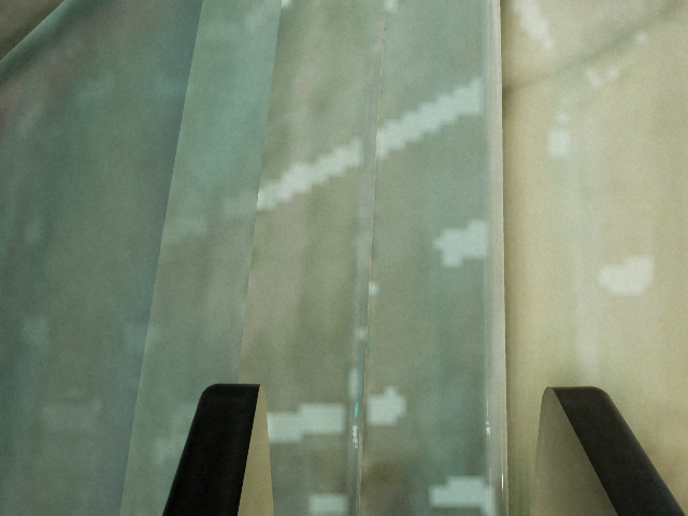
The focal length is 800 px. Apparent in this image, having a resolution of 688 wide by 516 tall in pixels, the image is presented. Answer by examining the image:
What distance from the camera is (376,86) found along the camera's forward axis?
131mm

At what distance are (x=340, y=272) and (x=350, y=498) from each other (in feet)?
0.110

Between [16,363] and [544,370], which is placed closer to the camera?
[544,370]

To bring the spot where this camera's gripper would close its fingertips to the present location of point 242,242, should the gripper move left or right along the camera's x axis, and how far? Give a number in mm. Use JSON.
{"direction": "left", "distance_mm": 25}

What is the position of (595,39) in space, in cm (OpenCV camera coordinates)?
(3.9, -3.4, 12.4)

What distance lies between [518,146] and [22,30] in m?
0.338

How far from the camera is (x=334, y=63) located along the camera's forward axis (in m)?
0.140

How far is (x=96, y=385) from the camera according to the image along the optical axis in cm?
15.1

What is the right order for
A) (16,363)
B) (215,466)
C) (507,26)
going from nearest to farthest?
(215,466)
(507,26)
(16,363)

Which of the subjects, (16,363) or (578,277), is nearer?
(578,277)

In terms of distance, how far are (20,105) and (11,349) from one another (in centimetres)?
6.9

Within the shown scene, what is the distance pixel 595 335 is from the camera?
11.3 centimetres

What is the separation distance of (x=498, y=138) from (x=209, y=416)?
58mm

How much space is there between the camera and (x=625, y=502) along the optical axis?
6.7cm

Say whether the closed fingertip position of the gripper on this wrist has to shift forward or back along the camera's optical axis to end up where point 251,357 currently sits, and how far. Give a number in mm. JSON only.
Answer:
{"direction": "forward", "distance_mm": 38}

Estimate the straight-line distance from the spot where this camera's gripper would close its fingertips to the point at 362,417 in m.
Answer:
0.020

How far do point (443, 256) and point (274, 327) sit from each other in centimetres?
3.3

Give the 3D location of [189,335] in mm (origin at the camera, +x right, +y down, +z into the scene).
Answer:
(-28, 14, 144)

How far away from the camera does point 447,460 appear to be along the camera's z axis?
100mm

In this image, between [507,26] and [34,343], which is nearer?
[507,26]

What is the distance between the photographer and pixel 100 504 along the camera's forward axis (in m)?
0.142

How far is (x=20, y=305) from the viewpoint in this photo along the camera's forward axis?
162 mm

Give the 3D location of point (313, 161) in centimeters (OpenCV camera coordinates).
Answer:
(-0.5, -1.6, 13.6)

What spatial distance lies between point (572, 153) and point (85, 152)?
10.2cm

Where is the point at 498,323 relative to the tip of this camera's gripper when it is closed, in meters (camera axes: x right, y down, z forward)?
(0.013, -0.015, 0.010)

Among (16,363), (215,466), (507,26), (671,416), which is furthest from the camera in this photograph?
(16,363)

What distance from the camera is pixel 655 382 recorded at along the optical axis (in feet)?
0.339
